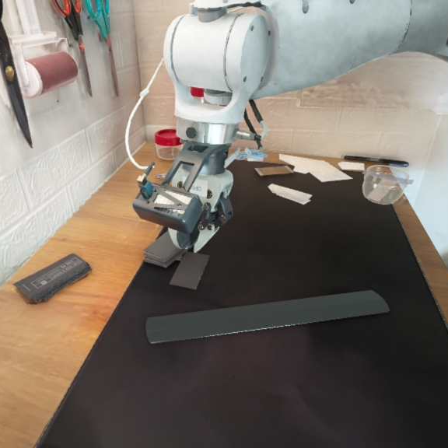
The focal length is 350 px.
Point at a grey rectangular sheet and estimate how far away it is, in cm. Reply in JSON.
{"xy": [188, 275], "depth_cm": 49.4}
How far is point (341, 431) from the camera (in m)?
0.318
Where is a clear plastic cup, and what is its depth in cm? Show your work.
Pixel: (390, 188)
Edge pixels: (380, 203), (386, 179)
Size in the image = √((386 - 380)² + (203 - 179)²) = 25 px
Physical size ≈ 4.9 cm
Depth = focal length · physical size / size in the image = 350 · 4.9 / 25 = 68.6 cm
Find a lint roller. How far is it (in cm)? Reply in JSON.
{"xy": [54, 69], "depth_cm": 48.1}
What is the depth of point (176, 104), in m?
0.405
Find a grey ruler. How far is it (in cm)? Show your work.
Pixel: (205, 323)
Edge pixels: (146, 331), (384, 301)
Size in the image = √((384 - 146)² + (331 - 301)²) = 240 px
Physical size ≈ 30.9 cm
Depth = focal length · physical size / size in the image = 350 · 30.9 / 240 = 45.1 cm
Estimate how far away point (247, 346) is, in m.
0.396
